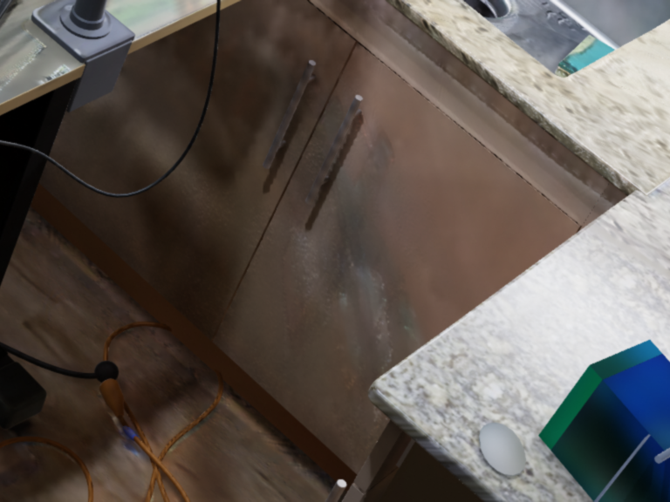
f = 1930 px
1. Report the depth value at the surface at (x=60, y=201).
Close to 3.11 meters.
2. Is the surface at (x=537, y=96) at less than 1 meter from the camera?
no
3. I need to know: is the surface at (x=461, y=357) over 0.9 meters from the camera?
yes
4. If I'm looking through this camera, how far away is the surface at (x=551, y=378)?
2.09 meters, roughly.
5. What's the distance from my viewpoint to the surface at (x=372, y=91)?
It's roughly 2.63 meters from the lens.
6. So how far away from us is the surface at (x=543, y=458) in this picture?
It's 2.00 meters away.
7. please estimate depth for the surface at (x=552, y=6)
2.93 meters from the camera.
